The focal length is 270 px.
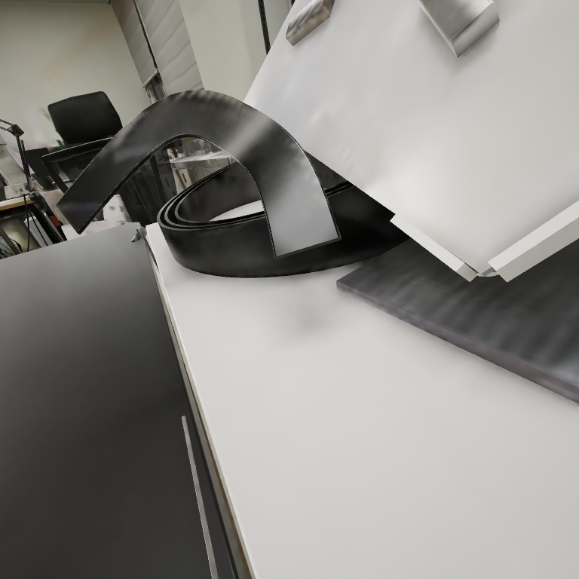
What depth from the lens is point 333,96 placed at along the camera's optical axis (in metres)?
0.133

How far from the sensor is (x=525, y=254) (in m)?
0.063

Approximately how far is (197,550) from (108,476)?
7.6cm

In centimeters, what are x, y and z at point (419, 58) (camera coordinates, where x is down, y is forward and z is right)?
(-8.6, 10.0, 4.9)

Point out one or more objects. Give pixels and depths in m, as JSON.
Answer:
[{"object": "black coiled strap", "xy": [361, 231], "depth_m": 0.141}, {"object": "office chair", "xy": [65, 114], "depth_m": 1.034}]

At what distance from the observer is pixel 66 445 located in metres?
0.183

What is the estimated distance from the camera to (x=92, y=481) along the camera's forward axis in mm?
159

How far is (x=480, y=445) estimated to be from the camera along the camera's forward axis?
6.3 cm

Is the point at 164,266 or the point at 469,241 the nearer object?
the point at 469,241

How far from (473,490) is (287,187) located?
102mm

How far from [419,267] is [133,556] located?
0.628 ft

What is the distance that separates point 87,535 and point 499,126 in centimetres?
24.5

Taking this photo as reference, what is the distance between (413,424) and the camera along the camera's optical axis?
6.9 centimetres

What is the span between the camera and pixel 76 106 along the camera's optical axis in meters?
1.027

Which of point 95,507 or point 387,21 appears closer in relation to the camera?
point 387,21

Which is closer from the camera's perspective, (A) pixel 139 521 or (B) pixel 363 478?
(B) pixel 363 478

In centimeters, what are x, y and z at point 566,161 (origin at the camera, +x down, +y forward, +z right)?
(-3.0, 6.3, 6.6)

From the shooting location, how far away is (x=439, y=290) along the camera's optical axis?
0.349ft
